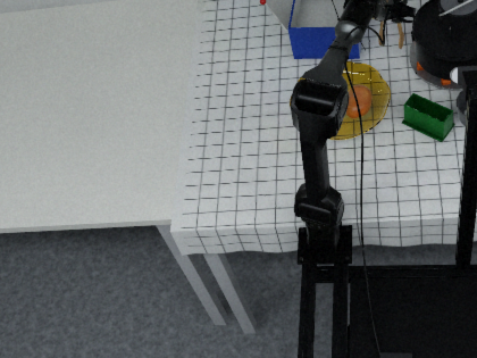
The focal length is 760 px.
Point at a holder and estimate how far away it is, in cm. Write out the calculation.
Location: (416, 115)
Opposite edges: (403, 104), (451, 129)
Apparent span = √((451 − 403)² + (129 − 104)²) = 54 px
Physical span ≈ 13.1 cm
Depth = focal length × physical span ÷ apparent span = 760 × 13.1 ÷ 54 = 184.4 cm
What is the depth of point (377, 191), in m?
1.774
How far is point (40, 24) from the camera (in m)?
2.313
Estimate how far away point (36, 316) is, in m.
2.645
